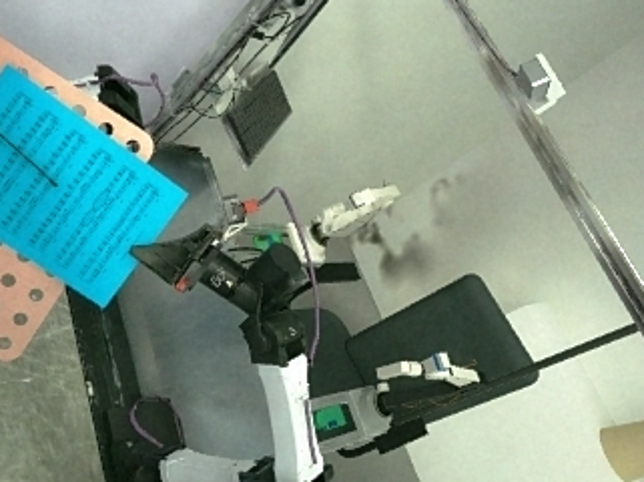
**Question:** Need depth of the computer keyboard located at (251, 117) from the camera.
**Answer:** About 4.8 feet from the camera.

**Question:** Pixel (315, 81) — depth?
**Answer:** Approximately 6.4 feet.

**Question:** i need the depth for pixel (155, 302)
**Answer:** Around 4.6 feet.

